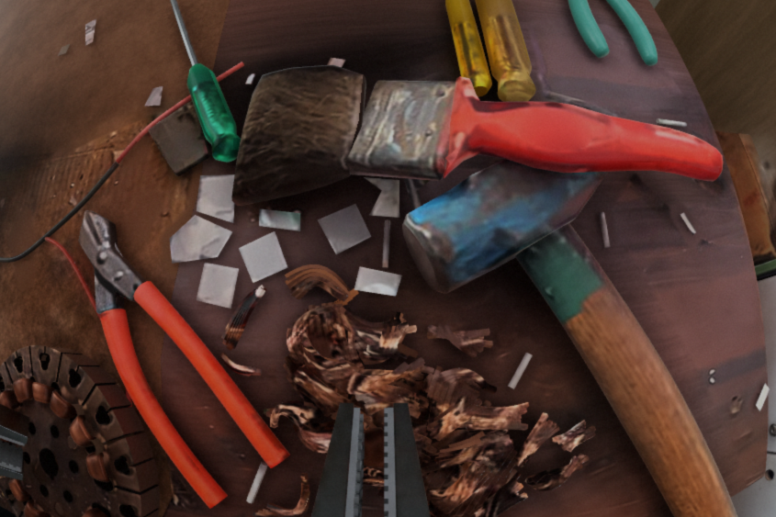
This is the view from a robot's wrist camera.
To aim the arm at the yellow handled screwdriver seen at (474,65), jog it 2 inches right and 5 inches up.
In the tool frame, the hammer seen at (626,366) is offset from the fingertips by 4 inches right, 0 inches up and 1 inch forward.
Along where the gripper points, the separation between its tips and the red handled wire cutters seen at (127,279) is 2 inches.
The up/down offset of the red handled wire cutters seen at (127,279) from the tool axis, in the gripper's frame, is 1 inch up.
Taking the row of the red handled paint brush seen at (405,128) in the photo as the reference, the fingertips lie below it.
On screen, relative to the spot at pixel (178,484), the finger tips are higher.
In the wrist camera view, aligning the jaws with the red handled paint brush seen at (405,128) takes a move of 0 inches right and 4 inches up.
